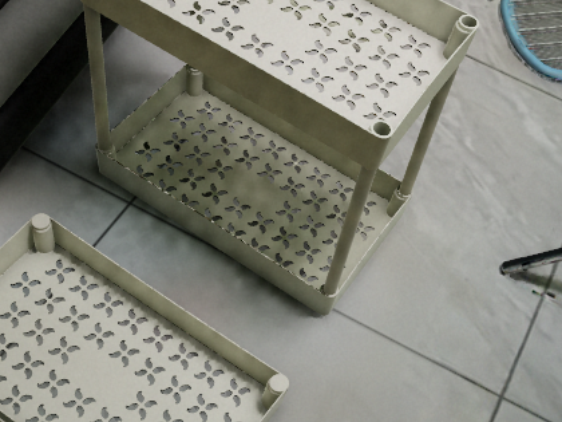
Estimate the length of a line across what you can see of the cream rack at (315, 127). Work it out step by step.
Real size ≈ 42.0 cm
Opposite edges: (83, 7), (417, 175)
Apparent size = √((417 − 83)² + (175 − 7)²) = 374 px
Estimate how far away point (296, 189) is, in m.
1.088
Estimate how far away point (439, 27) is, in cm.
86.9
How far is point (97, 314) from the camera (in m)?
0.946
